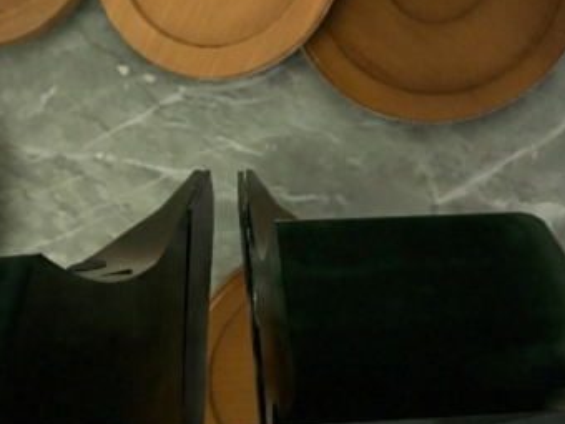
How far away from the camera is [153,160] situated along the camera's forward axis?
0.182 m

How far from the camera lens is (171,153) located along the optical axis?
0.182 m

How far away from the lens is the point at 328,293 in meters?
0.034

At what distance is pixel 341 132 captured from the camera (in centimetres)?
18.3

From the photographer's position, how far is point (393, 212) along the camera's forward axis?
0.629 ft

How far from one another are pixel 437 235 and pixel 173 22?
148mm

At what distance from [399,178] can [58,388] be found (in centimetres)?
16.5

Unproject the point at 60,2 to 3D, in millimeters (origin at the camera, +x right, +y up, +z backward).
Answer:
(-82, 77, -157)

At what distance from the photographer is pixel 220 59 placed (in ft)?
0.509

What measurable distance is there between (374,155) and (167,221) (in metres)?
0.109

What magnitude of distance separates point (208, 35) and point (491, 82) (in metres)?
0.103

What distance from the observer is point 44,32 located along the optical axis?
6.49 inches

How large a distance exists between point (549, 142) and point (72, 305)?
0.638ft

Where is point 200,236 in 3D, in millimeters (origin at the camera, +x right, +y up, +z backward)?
(-21, -6, -120)

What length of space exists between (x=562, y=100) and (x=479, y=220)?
0.589 ft

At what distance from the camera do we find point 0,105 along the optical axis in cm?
17.4

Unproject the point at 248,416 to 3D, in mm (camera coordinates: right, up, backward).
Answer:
(-15, -81, -199)

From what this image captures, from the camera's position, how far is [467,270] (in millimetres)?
35
